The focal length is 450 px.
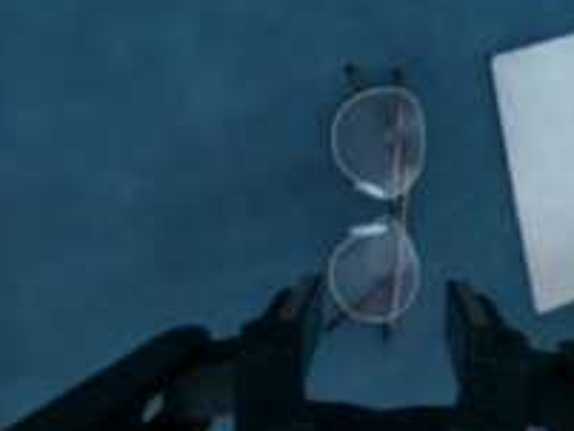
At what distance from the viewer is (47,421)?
92mm

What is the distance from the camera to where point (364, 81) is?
20.8cm

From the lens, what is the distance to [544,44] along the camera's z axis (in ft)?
0.677

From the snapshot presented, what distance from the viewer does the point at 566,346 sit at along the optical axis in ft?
0.321

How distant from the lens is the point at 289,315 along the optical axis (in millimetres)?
128

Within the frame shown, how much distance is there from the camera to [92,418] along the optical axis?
92 millimetres

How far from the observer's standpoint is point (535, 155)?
22.1 centimetres

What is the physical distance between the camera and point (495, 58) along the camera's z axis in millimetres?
208

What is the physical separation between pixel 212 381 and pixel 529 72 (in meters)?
0.207

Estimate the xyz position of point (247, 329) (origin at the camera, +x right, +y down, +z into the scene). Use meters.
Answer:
(-0.006, 0.028, 0.120)

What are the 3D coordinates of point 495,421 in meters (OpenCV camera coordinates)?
(0.036, 0.034, 0.070)
